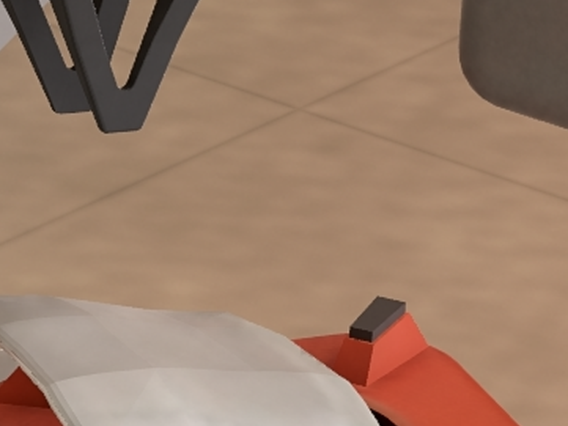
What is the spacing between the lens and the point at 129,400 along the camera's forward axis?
5.031ft

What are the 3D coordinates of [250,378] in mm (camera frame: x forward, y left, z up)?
(1569, 11, -55)

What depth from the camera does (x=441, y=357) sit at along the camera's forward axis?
5.394 ft

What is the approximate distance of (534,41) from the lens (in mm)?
1711

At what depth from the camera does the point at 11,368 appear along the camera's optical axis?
1.776 metres

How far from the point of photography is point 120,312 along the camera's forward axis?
160.5 centimetres

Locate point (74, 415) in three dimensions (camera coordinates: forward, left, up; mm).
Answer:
(1523, 67, -65)

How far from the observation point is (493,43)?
172.3 centimetres

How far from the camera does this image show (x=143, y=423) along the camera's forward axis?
152.6cm

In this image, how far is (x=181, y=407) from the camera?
153.8cm

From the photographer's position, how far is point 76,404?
60.12 inches

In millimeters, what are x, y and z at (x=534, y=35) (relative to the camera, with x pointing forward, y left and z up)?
(1711, -90, 64)
